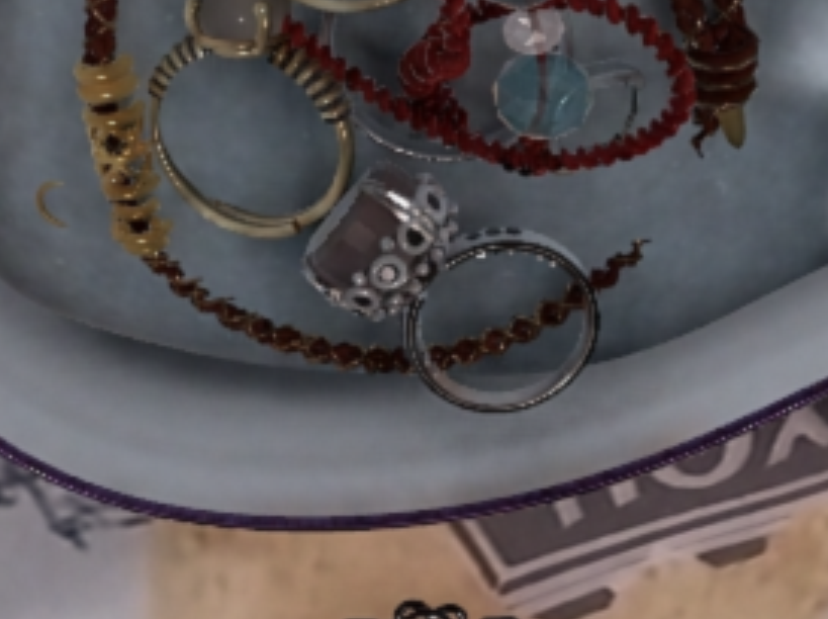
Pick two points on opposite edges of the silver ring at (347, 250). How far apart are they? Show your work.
Physical span ≈ 1.6 cm
Edges: (403, 352), (510, 228)
Span in pixels = √((510 - 403)² + (352 - 228)²) = 164 px
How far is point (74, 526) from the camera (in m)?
0.119
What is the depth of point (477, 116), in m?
0.079
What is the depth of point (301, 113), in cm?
7.9
